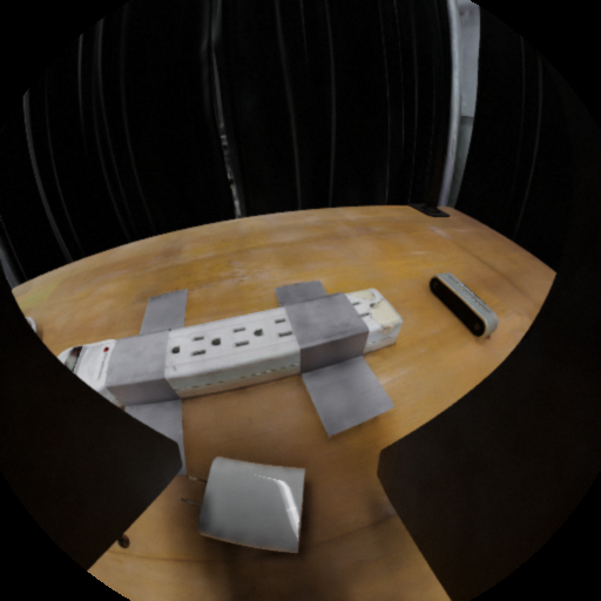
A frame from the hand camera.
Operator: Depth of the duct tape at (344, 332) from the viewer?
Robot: 14.7 cm
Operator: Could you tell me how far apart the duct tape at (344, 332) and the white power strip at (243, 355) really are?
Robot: 6.4 cm
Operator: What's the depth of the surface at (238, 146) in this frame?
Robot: 34.0 cm
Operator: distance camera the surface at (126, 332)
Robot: 18.5 cm
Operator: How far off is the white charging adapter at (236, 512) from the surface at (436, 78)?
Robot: 65.1 cm
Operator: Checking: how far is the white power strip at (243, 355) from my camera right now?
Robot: 13.6 cm
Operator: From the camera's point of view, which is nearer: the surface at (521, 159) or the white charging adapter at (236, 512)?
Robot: the white charging adapter at (236, 512)
